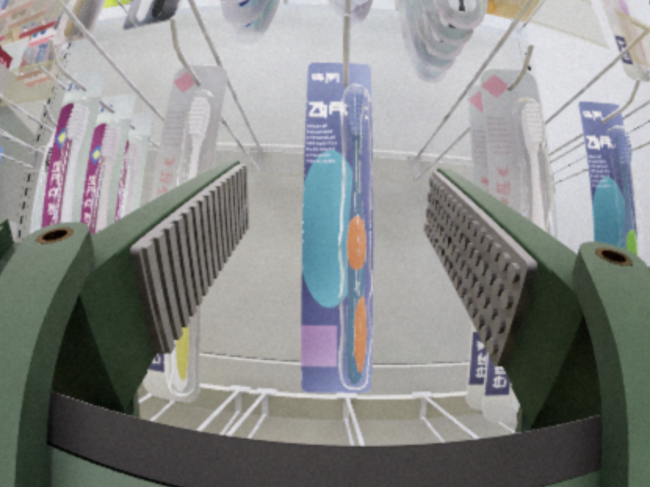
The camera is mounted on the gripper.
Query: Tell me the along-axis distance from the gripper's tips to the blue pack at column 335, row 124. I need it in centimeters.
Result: roughly 12.4 centimeters
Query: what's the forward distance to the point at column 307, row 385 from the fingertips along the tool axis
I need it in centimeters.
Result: roughly 4.7 centimeters
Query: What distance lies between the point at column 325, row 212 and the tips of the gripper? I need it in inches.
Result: roughly 4.1 inches
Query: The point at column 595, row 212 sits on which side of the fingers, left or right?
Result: right
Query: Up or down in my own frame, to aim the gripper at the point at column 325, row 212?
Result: down
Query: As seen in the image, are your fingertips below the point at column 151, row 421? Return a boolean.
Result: false
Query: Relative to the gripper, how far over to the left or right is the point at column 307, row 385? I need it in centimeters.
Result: left 1.9 centimeters
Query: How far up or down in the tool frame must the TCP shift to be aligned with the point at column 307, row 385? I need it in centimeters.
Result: down 13.5 centimeters
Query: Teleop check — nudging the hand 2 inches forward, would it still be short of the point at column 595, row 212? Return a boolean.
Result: true
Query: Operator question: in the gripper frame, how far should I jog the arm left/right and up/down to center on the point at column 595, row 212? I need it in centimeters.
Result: right 20.0 centimeters and down 4.1 centimeters
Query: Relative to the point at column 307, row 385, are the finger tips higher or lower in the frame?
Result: higher
